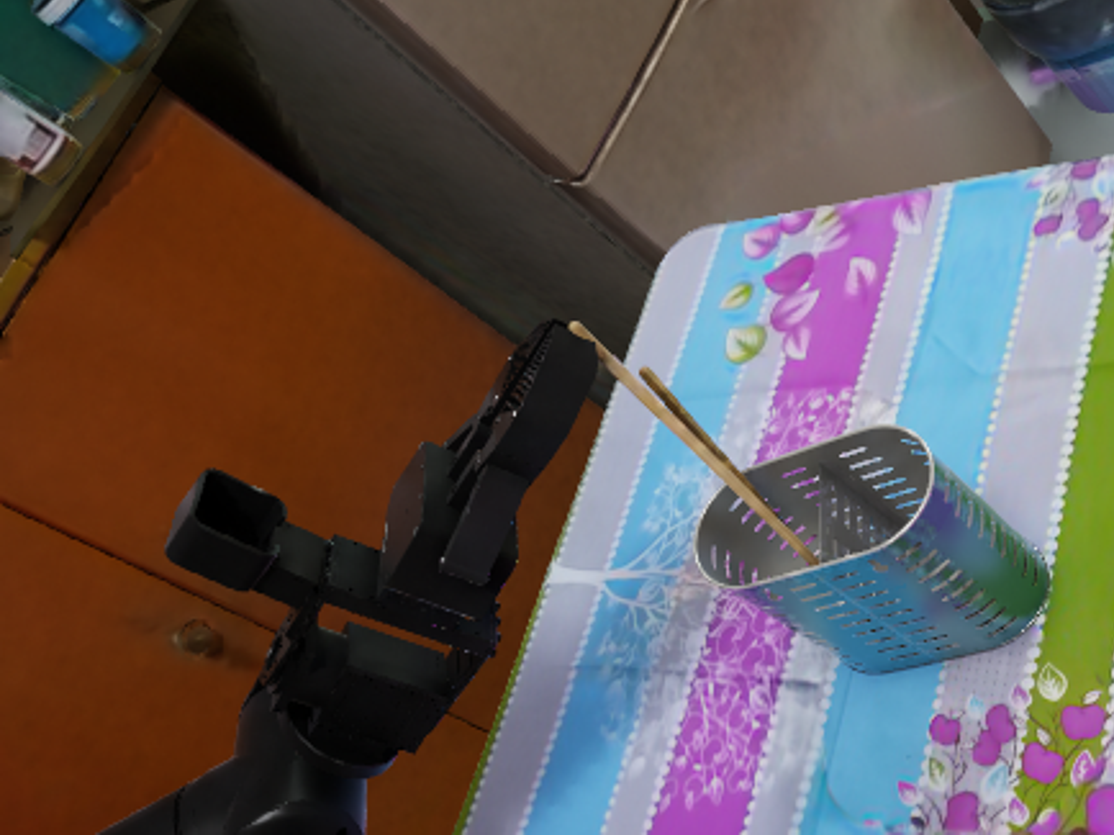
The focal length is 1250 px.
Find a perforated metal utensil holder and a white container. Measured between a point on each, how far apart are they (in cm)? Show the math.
Perforated metal utensil holder: at (915, 594), depth: about 66.0 cm
White container: at (47, 158), depth: about 108.9 cm
Difference across the image: about 72.8 cm
Depth difference = 108.9 - 66.0 = 42.9 cm
Distance = sqrt(difference across the image^2 + depth difference^2) = sqrt(72.8^2 + 42.9^2) = 84.5 cm
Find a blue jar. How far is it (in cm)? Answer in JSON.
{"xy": [111, 29], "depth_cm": 112.1}
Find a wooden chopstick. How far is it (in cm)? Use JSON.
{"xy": [666, 417], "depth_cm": 62.6}
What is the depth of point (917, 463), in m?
0.689
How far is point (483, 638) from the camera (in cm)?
66.1
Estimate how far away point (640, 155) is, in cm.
126.6
